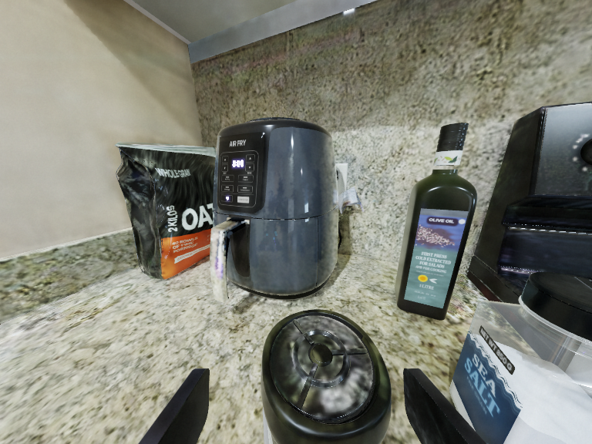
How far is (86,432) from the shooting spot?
0.172m

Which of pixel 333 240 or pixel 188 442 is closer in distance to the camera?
pixel 188 442

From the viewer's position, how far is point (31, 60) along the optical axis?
0.310 metres

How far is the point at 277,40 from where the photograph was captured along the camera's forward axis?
1.484 feet

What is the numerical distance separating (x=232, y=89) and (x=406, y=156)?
535mm

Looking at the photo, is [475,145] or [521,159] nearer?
[521,159]

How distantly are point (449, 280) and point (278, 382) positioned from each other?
322 millimetres

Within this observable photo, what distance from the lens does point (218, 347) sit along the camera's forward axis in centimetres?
25.5

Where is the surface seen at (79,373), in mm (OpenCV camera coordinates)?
(-278, 194, 223)

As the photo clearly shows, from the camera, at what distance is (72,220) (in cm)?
37.2

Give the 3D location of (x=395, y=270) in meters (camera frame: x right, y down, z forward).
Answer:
(0.254, 0.124, 0.448)

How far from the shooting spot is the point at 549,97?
1.018 feet

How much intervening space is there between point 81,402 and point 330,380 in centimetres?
31.8

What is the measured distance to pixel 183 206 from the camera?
0.445 meters

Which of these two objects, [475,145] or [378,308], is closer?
[378,308]

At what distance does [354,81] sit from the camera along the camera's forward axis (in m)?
0.412

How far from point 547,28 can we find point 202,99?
797 mm
